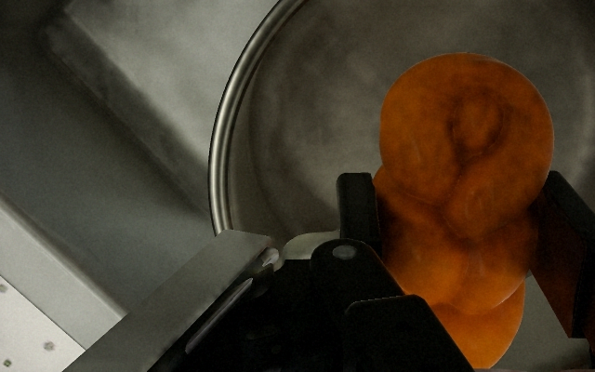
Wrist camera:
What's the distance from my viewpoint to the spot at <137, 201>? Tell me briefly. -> Somewhere near 205 mm.
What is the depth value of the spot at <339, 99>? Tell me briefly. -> Maybe 222 mm.
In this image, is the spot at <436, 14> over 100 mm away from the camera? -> yes
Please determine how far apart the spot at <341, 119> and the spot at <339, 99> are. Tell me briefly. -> Somewhere around 7 mm.
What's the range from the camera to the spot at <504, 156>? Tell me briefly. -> Somewhere near 143 mm.
